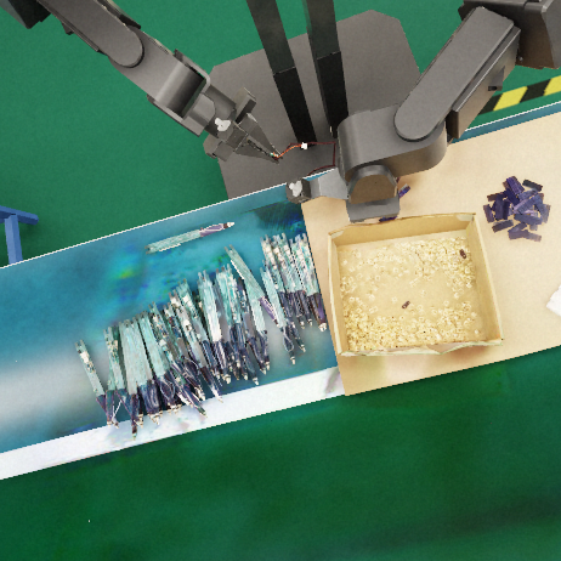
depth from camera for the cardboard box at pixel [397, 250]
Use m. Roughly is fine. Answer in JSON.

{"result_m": 0.67}

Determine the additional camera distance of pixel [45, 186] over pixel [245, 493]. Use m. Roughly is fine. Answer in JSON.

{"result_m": 1.02}

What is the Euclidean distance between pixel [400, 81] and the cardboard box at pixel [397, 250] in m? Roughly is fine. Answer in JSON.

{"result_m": 0.76}

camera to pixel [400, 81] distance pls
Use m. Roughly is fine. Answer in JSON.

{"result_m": 1.23}

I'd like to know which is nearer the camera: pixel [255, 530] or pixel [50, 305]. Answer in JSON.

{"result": "pixel [255, 530]"}

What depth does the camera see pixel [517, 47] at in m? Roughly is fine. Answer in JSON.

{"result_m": 0.46}

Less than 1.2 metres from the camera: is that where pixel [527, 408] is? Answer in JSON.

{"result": true}

